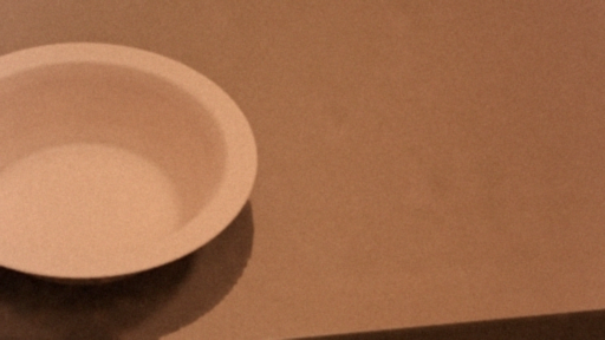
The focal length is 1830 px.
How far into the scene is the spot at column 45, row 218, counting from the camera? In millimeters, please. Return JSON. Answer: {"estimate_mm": 855}
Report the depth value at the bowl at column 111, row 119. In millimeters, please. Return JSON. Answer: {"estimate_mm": 893}
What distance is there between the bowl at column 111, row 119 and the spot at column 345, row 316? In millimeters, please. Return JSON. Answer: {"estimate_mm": 158}
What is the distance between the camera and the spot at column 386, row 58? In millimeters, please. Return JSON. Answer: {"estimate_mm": 968}
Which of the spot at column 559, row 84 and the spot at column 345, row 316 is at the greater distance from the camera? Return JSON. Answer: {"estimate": "spot at column 559, row 84"}
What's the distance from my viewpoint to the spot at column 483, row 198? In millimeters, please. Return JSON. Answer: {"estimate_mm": 893}
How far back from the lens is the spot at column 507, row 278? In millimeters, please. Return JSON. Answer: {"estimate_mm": 854}
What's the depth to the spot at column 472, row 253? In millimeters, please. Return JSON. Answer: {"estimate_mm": 864}
